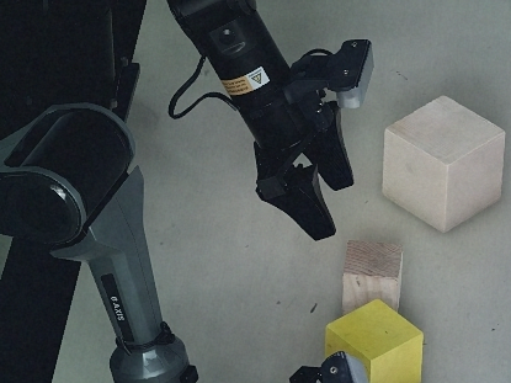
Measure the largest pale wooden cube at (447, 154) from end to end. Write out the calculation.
True span ≈ 11.1 cm
Endpoints: (412, 214), (473, 112)
Span in the image = √((473 − 412)² + (214 − 112)²) = 119 px
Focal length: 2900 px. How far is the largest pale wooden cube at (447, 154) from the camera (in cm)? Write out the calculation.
Depth = focal length × true span ÷ span in the image = 2900 × 11.1 ÷ 119 = 270.5 cm
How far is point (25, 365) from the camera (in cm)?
366.9
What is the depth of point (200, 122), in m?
2.816
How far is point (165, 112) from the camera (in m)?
2.827
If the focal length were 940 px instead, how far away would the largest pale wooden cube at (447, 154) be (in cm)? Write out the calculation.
Depth = focal length × true span ÷ span in the image = 940 × 11.1 ÷ 119 = 87.7 cm
